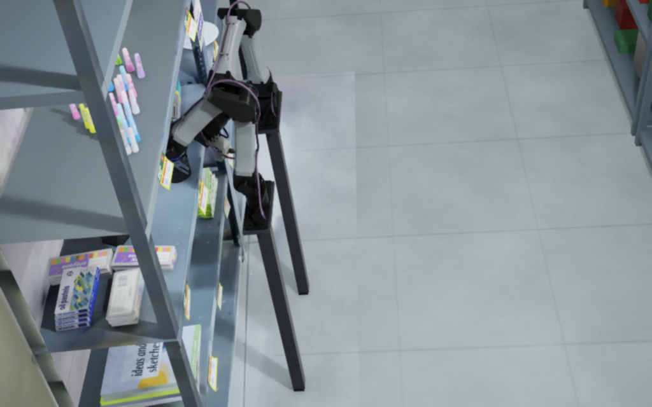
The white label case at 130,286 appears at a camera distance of 2.40 m.
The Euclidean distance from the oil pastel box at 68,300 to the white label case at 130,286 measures 0.16 m.
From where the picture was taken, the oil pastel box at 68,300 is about 2.34 m away.
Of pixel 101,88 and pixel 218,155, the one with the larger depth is pixel 218,155.
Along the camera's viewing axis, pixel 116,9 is 1.99 m out.
